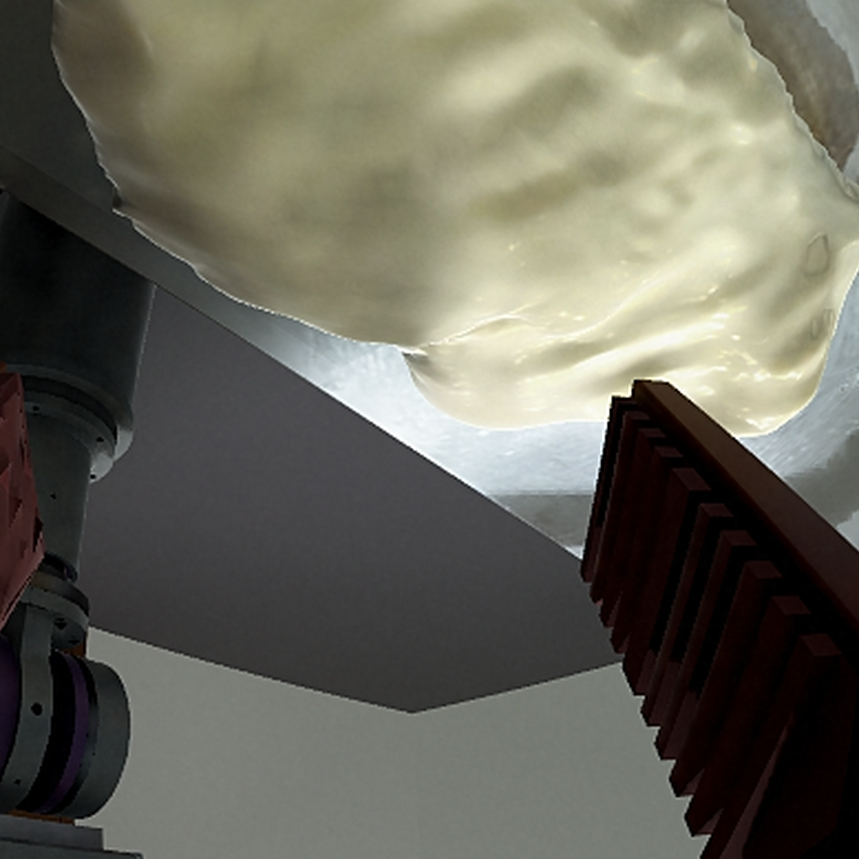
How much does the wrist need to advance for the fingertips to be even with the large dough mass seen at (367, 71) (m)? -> 0.148m
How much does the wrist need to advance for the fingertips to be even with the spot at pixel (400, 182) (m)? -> 0.155m
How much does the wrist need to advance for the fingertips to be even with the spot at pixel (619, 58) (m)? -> 0.150m
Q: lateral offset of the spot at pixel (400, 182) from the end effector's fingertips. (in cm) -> Right by 1.8cm
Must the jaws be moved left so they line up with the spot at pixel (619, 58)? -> No
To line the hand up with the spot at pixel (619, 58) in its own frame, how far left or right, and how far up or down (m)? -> Right by 0.078m, up by 0.054m
